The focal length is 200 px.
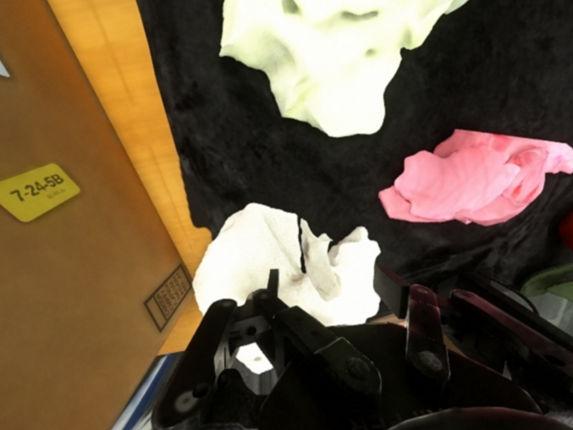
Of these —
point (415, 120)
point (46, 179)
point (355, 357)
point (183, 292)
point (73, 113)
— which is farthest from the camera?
point (183, 292)

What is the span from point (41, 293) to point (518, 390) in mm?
236

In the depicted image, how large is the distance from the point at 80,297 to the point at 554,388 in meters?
0.253

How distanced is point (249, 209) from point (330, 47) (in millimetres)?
169

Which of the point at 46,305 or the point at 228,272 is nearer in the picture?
the point at 46,305

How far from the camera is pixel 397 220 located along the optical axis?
0.265 meters

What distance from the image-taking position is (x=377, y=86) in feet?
0.672

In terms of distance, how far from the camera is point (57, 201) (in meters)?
0.157

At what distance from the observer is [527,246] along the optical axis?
0.275m

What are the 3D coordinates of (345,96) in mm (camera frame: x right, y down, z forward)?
(62, -120, 206)

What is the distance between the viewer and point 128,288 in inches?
7.47

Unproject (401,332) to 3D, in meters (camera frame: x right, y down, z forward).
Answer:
(0.051, 0.051, 0.084)

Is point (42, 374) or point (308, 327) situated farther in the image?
point (42, 374)

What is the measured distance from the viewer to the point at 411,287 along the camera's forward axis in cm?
11.2

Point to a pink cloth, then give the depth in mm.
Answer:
(518, 169), 234 mm

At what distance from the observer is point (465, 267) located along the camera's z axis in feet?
0.909

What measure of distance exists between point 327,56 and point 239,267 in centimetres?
23.6

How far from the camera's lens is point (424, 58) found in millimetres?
215
